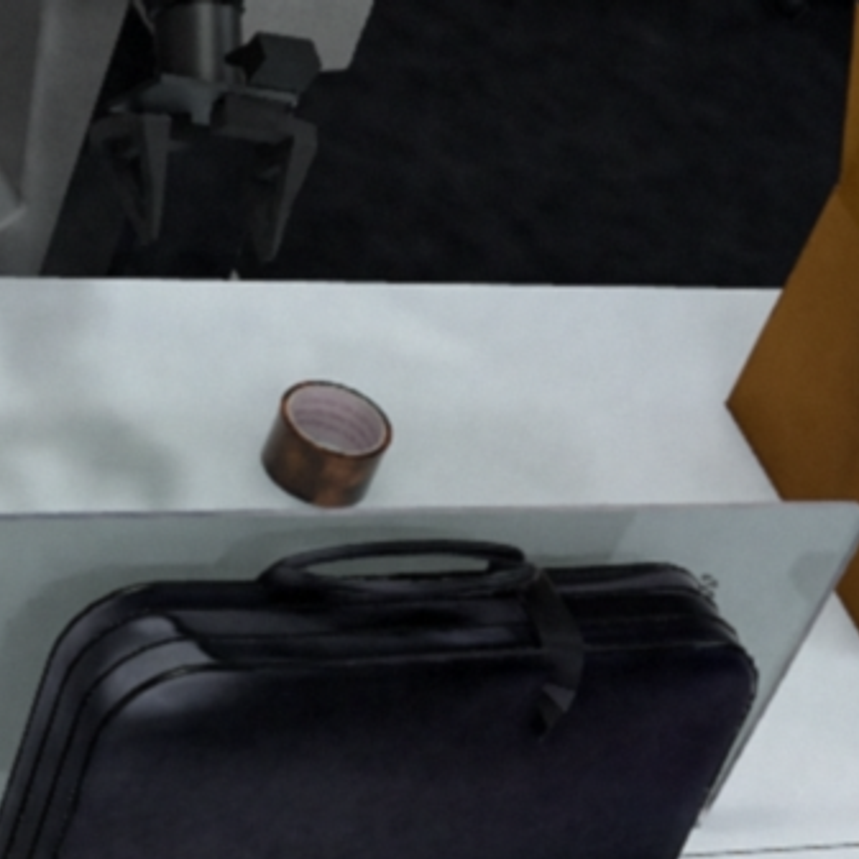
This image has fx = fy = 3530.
depth of the black laptop bag seen at 198,852
1) 1.00 metres
2) 2.02 metres

2) 2.02 metres

Teleop here, how wide is the brown tape roll seen at 325,476 so I can set the jaws?
1) 0.28 metres
2) 0.13 metres
3) 0.08 metres
4) 0.19 metres

3) 0.08 metres

